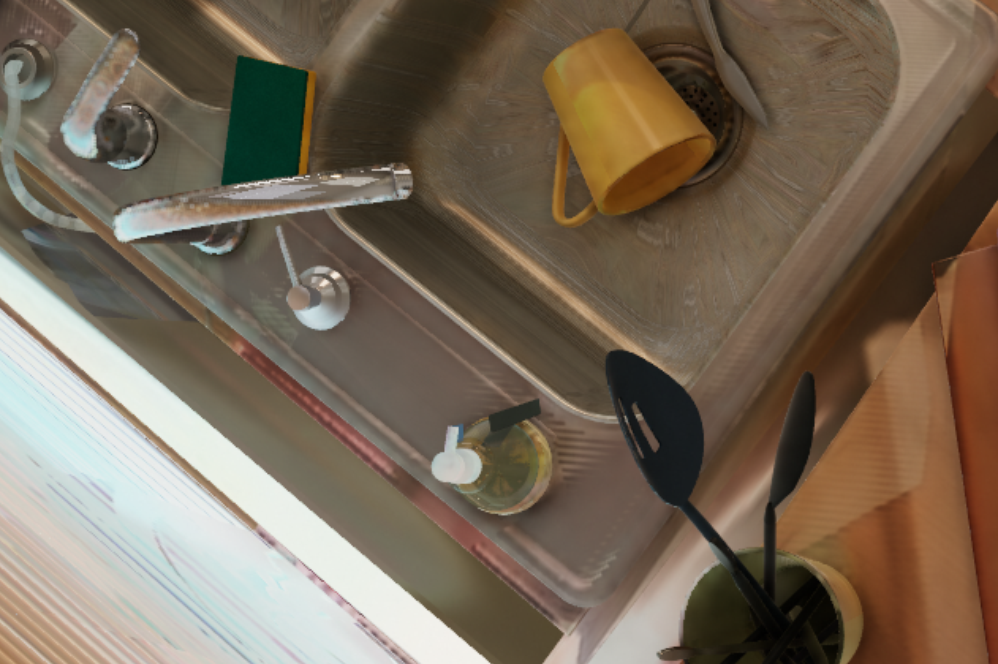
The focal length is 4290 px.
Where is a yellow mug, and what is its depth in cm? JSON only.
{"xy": [600, 101], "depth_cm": 333.9}
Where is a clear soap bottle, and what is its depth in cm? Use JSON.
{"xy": [494, 440], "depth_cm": 317.2}
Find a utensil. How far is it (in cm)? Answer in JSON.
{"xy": [791, 456], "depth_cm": 294.8}
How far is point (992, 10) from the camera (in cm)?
314.7
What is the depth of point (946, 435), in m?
3.155
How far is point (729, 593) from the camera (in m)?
3.146
